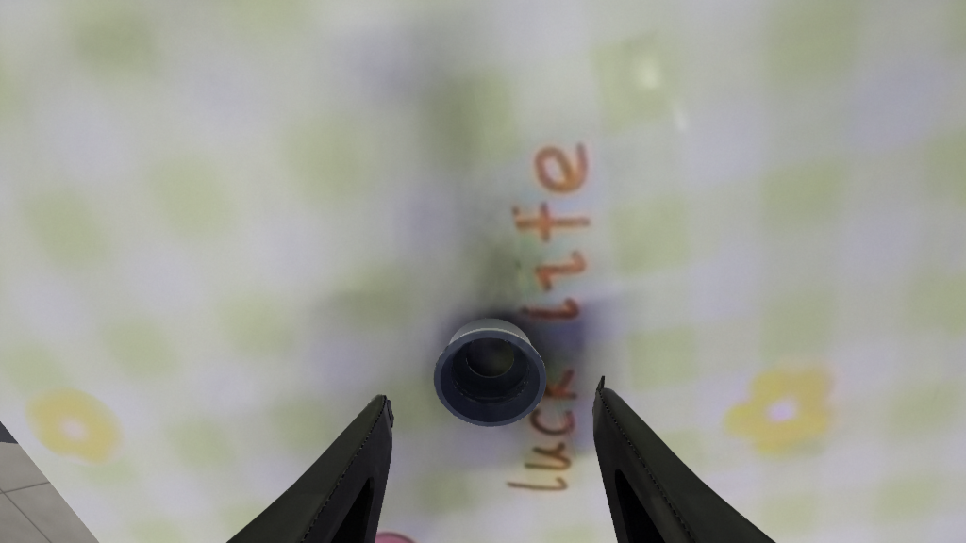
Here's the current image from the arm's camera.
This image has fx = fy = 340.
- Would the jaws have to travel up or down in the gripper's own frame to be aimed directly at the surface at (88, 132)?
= up
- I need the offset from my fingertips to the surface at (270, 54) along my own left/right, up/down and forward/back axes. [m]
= left by 0.063, up by 0.087, forward by 0.048
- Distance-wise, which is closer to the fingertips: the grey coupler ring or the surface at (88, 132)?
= grey coupler ring
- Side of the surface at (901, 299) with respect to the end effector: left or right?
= right
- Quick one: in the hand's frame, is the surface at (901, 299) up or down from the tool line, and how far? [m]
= up by 0.017
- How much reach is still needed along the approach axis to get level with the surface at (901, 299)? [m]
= 0.031
